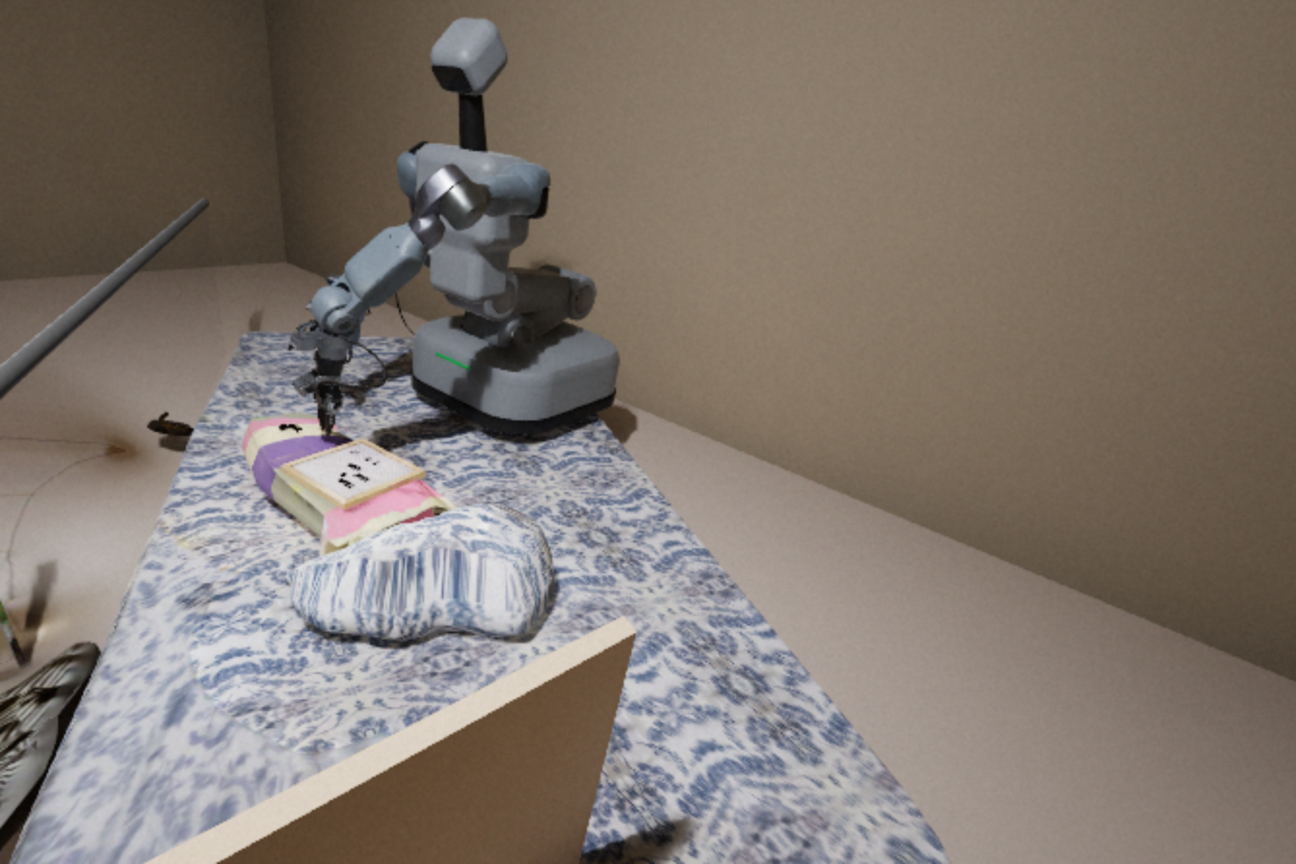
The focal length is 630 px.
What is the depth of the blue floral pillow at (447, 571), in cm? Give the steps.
Real span ≈ 51.5 cm
Opposite edges: (285, 578), (553, 568)
Span in the image = sqrt((553 - 285)^2 + (578 - 568)^2) = 268 px
Distance from the camera = focal length * real span / span in the image = 630 * 51.5 / 268 = 121.1 cm
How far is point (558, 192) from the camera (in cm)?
279.9
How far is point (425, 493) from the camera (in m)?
1.455
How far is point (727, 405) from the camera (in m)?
2.621
